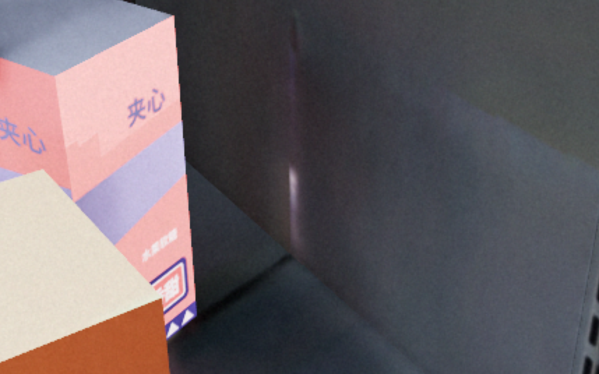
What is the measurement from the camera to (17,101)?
521 mm

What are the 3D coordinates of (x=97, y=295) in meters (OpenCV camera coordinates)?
(-0.071, 0.038, 0.374)

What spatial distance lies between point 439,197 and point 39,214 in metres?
0.22

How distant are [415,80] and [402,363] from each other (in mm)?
180

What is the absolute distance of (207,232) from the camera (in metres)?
0.74

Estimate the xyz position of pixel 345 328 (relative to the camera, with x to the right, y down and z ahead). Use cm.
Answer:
(2.8, 8.7, 65.3)

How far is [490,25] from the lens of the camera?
47.8cm

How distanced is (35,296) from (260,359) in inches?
10.74

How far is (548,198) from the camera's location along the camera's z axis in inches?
18.92

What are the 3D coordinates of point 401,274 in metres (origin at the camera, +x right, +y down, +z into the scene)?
(0.059, 0.050, 0.608)

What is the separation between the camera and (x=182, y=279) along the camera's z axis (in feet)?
2.09

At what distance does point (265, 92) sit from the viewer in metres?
0.68

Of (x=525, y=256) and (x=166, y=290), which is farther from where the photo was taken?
(x=166, y=290)

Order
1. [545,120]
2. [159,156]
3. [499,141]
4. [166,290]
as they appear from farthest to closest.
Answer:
1. [166,290]
2. [159,156]
3. [499,141]
4. [545,120]

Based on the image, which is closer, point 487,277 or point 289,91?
point 487,277

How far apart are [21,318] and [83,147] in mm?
176

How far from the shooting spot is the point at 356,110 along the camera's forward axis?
59.6 centimetres

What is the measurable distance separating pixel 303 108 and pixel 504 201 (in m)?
0.18

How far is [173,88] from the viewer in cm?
57.4

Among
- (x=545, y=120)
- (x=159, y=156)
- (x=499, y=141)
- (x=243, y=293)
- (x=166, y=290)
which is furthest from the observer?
(x=243, y=293)

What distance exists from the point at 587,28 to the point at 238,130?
34.4 centimetres

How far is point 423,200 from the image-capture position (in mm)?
566

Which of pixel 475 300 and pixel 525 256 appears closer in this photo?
pixel 525 256
